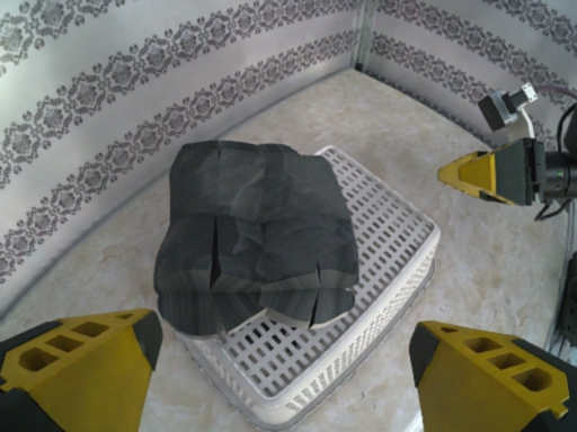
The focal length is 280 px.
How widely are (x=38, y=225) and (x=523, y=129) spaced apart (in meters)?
0.689

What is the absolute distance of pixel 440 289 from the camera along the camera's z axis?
359 millimetres

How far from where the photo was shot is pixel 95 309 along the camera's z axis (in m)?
0.334

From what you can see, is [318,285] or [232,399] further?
[232,399]

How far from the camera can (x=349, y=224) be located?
9.66 inches

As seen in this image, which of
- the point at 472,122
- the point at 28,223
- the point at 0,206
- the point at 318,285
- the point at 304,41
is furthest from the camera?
the point at 472,122

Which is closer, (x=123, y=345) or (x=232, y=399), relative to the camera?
(x=123, y=345)

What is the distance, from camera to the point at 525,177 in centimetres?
18.7

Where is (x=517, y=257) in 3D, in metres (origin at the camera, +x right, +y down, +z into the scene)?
(0.415, 0.074, 0.382)

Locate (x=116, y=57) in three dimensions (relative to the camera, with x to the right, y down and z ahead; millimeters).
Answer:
(-242, -223, 297)

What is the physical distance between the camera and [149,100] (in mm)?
386

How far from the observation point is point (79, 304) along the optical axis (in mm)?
336

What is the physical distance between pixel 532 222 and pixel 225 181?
1.942ft

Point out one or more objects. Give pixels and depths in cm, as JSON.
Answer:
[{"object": "white plastic basket", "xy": [285, 405], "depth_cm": 21.0}]

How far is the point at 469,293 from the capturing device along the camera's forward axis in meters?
0.353

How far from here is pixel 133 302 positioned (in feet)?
1.134

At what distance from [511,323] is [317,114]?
545mm

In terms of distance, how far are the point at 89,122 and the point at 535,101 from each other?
0.894 metres
